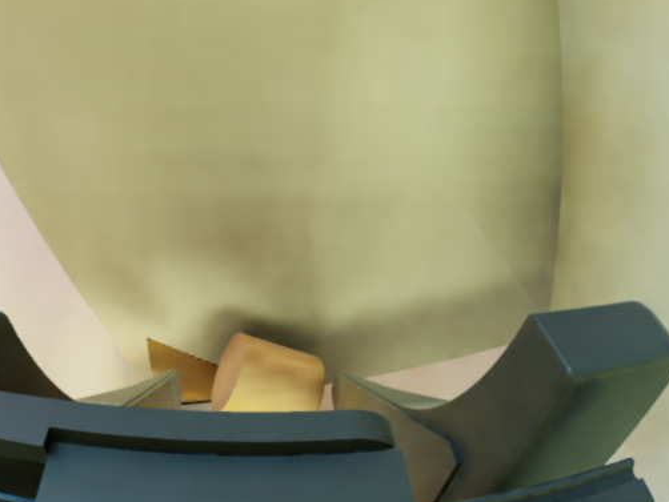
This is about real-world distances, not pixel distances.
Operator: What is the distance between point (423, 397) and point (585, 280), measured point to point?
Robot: Approx. 0.067 metres
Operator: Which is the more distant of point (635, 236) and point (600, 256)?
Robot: Point (600, 256)
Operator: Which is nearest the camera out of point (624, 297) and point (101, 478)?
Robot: Point (101, 478)
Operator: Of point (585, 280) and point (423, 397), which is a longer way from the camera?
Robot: Point (585, 280)
